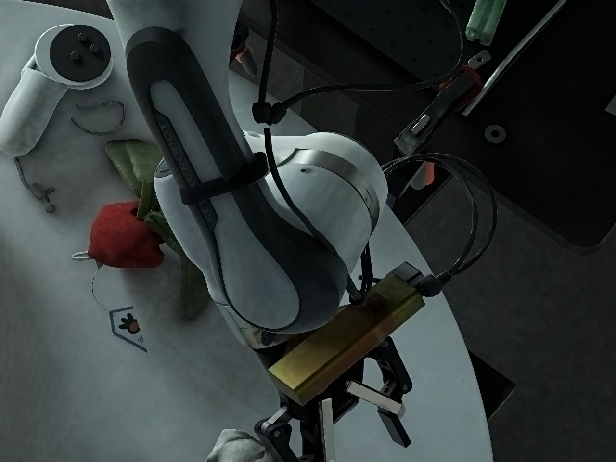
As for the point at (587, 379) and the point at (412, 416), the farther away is the point at (587, 379).
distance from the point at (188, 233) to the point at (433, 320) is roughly 0.3 meters
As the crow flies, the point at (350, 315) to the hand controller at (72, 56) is 0.4 meters.
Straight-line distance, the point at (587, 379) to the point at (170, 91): 1.3 meters.
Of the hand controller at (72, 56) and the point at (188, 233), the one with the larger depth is the hand controller at (72, 56).
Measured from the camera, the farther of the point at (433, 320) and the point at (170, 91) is the point at (433, 320).
